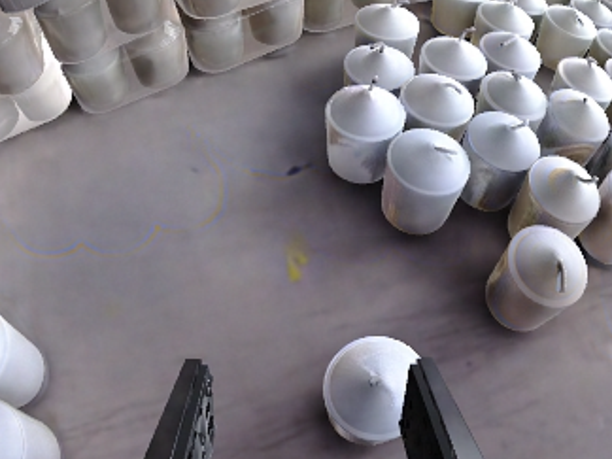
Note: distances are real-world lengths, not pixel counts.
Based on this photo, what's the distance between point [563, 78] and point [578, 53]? About 2 inches.
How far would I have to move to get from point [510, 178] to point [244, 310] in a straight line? About 5 inches.
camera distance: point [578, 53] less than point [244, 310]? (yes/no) No.
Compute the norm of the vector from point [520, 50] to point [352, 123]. About 5 inches.
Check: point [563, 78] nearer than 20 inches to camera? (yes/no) Yes.
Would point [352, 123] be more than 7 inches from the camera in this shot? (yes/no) Yes.
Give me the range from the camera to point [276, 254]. About 9 inches.
